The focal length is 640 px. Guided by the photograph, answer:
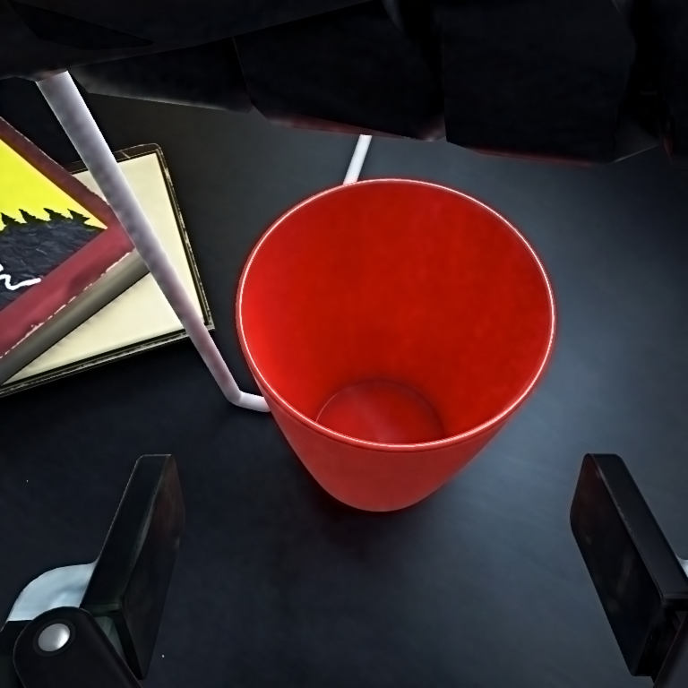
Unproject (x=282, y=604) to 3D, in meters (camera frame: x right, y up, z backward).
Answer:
(-0.021, -0.088, -0.216)

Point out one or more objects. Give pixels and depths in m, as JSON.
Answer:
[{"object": "red cup", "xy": [447, 346], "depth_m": 0.217}, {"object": "cream book", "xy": [107, 338], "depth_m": 0.245}]

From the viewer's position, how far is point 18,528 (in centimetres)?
22.8

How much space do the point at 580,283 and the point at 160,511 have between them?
215 millimetres

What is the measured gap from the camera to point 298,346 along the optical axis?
8.18 inches

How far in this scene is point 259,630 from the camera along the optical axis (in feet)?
0.696

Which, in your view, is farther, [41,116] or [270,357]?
[41,116]

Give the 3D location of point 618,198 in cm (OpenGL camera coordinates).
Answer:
(12.9, 6.8, -29.9)

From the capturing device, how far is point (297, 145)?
0.316 meters

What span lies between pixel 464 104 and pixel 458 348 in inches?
7.59

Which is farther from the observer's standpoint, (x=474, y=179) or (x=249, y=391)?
(x=474, y=179)

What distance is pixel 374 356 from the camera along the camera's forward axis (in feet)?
0.785

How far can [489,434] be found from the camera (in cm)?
14.5

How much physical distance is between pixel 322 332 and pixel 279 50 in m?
0.193

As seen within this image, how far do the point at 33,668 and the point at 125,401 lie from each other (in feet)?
0.553

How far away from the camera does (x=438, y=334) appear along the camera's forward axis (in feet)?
0.710

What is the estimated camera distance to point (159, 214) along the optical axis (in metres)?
0.274
